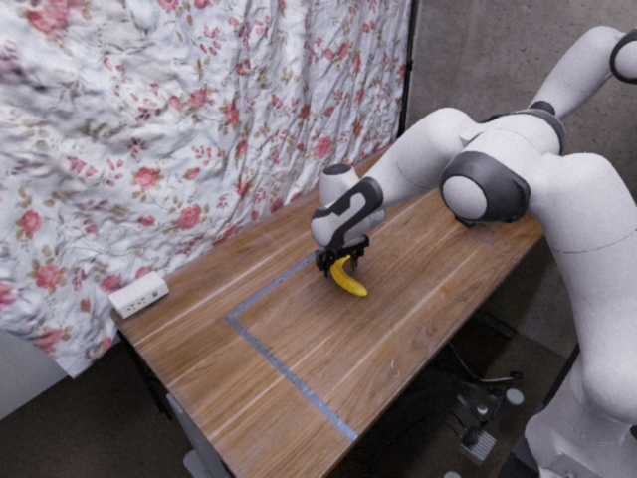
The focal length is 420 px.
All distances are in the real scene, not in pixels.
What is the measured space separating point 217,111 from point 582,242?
35.18 inches

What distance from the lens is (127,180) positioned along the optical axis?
0.990 m

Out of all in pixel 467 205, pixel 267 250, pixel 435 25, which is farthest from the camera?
pixel 435 25

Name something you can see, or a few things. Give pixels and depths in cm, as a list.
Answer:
- white power socket box (148, 283): 117.1 cm

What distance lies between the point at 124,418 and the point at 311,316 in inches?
48.97

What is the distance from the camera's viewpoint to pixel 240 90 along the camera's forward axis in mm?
1127

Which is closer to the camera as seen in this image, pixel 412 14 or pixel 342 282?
pixel 342 282

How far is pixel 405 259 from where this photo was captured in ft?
4.152

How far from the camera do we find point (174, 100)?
100.4 cm

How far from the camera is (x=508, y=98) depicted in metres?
1.574

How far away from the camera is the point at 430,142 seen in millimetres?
634

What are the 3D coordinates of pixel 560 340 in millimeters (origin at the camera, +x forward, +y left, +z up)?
(1921, -1117, -466)

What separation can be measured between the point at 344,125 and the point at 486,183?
1.116 m

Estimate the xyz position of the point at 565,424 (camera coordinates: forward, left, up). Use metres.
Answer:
(0.717, -0.426, -0.319)

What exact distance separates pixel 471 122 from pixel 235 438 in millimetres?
759

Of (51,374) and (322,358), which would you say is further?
(51,374)

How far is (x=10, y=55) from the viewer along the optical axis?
726mm

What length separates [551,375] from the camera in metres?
1.892
